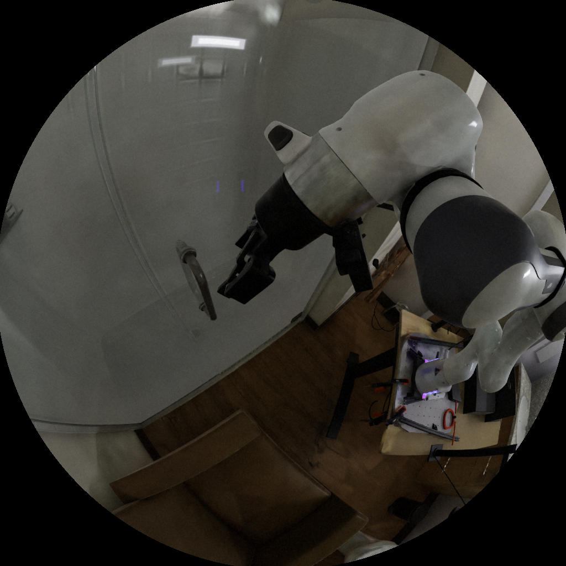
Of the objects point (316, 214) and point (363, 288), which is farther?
point (363, 288)

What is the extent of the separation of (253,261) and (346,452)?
1.592m

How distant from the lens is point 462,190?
8.4 cm

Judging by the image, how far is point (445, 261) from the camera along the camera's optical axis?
0.279 ft

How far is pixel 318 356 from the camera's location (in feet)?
4.751

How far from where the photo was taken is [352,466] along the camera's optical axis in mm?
950

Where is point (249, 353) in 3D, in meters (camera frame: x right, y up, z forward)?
(-0.243, -0.505, 1.342)

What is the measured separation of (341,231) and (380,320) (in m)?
1.820

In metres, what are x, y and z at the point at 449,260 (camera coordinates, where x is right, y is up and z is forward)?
(0.093, 0.013, 0.082)

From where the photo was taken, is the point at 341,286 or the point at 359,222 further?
the point at 341,286

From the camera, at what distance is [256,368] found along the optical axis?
132.0cm

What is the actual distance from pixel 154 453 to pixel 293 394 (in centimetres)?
109.6

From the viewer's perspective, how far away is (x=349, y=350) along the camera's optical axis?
4.971 ft

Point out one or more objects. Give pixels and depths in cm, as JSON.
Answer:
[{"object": "wooden slats", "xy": [377, 282], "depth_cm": 161.0}]

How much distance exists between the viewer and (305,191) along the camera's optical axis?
0.143 metres

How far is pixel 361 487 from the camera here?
832 mm

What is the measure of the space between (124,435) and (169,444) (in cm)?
34.9

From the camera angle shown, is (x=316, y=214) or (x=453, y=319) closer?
(x=453, y=319)
